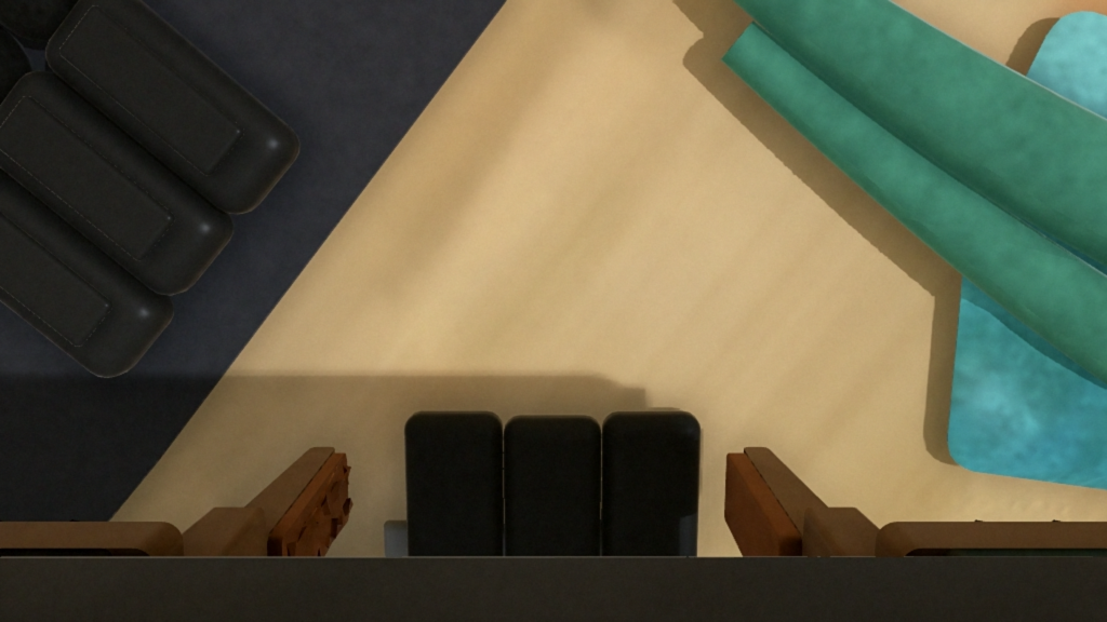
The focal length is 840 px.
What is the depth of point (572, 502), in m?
0.153
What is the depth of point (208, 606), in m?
0.061
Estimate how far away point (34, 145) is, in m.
0.134
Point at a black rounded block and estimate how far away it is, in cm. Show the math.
Position in the image: (145, 99)
Edges: (113, 121), (184, 36)
Span in the image = √((184 - 113)² + (121 - 36)²) = 111 px
True span ≈ 1.8 cm
Distance = focal length · true span / span in the image = 840 · 1.8 / 111 = 13.6 cm
